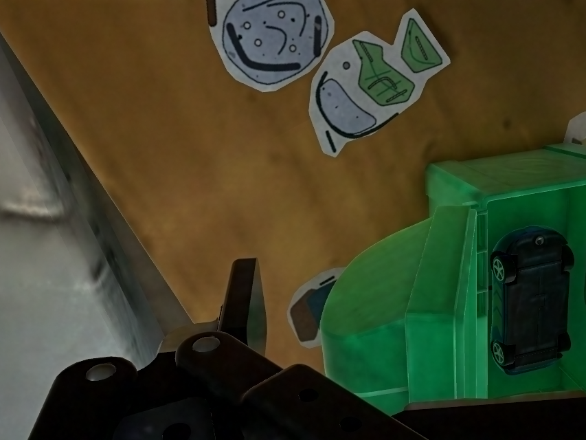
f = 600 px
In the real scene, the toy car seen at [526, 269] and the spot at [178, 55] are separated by 167 mm, point to point.
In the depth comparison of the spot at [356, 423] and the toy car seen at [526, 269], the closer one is the spot at [356, 423].
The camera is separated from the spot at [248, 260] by 151 mm.
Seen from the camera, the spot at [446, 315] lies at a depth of 135 mm.
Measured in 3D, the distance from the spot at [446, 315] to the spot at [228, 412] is 58 mm.
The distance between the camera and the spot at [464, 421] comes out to 90 mm.
